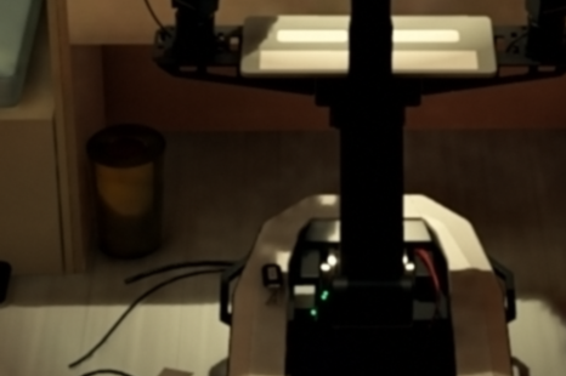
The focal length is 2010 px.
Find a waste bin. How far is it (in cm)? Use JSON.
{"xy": [132, 234], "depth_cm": 434.7}
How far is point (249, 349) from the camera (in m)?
3.766
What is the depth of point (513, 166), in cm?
475.0
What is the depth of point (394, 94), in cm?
375.3
